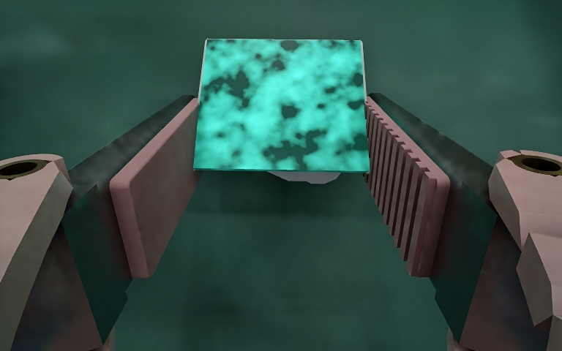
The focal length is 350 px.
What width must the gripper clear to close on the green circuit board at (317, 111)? about 4.6 centimetres
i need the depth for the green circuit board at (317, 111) about 9.5 centimetres
